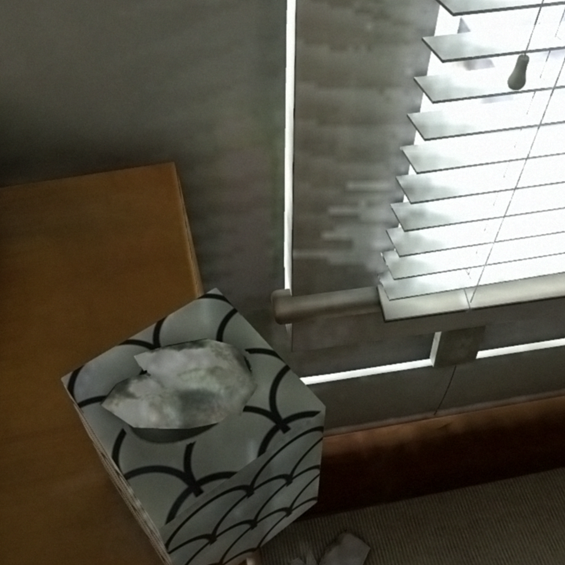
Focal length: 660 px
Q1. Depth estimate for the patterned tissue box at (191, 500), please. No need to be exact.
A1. 33 cm

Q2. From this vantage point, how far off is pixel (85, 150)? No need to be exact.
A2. 73 cm

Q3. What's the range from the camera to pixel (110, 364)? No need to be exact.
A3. 39 cm

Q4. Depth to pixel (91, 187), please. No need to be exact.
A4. 68 cm

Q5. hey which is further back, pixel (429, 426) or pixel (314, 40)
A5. Pixel (429, 426)

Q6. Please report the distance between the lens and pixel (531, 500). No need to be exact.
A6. 127 cm

